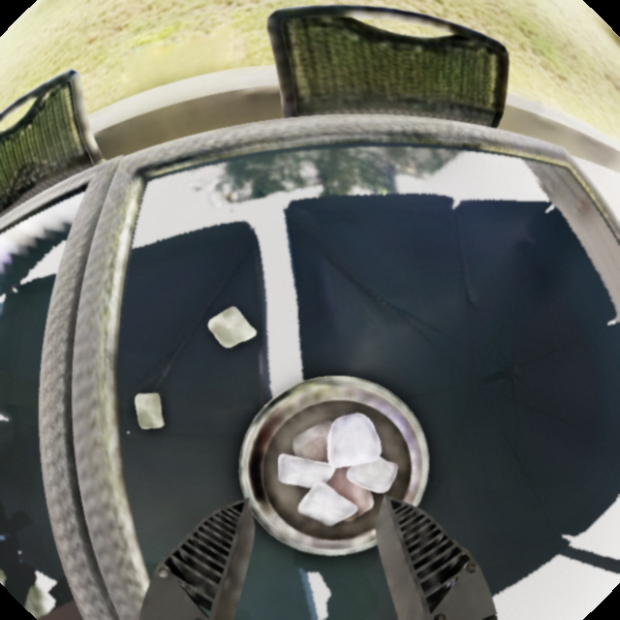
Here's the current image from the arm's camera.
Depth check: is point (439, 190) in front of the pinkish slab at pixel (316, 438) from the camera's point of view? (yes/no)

no

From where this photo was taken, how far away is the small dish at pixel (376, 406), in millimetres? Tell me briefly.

In this image, the depth of the small dish at pixel (376, 406) is roughly 159 millimeters.

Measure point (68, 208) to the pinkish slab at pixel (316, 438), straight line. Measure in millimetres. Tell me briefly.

Point (68, 208) and the pinkish slab at pixel (316, 438) sit about 405 millimeters from each other.

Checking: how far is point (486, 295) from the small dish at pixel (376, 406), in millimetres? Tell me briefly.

Point (486, 295) and the small dish at pixel (376, 406) are 143 millimeters apart.

